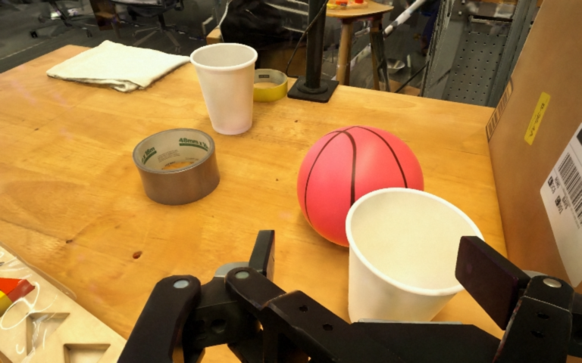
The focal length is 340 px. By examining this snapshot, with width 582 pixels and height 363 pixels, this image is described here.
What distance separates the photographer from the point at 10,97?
0.582m

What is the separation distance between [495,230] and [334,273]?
0.616ft

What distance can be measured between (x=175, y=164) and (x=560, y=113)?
0.414 meters

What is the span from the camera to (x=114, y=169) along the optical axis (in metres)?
0.438

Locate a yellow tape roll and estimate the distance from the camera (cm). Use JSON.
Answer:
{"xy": [280, 92], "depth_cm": 57.7}

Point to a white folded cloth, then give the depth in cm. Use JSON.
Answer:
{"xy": [135, 64], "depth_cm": 64.8}

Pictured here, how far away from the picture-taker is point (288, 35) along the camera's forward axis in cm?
86.0

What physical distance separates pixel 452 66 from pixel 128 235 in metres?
1.092

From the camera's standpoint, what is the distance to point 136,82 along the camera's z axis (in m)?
0.599

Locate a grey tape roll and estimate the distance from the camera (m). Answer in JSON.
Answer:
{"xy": [189, 189], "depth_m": 0.379}

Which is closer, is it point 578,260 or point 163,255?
point 578,260

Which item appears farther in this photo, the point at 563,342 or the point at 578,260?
the point at 578,260

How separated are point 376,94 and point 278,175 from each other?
0.280 meters

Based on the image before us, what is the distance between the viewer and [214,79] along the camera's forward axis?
432mm

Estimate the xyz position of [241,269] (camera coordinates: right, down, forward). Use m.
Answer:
(-0.017, 0.029, 0.113)

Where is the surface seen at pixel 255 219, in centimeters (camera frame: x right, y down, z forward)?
(-4.0, 4.2, 37.5)

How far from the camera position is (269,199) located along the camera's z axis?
0.399 metres

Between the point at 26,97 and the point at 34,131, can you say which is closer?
the point at 34,131

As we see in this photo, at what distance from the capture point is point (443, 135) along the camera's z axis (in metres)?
0.505

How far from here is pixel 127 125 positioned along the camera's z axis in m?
0.520
